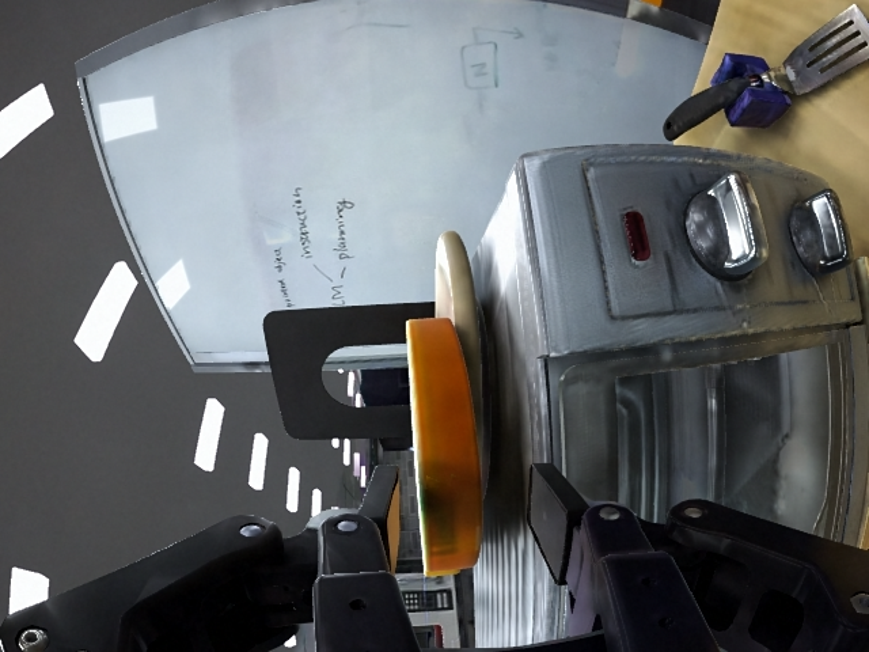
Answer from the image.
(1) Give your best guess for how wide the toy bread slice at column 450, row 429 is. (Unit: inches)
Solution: 0.8in
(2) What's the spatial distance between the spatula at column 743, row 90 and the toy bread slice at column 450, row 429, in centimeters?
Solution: 31.8cm
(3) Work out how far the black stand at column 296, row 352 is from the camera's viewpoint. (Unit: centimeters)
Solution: 28.6cm
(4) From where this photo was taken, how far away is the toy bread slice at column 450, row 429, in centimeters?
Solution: 12.2cm
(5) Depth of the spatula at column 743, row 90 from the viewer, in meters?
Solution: 0.183m
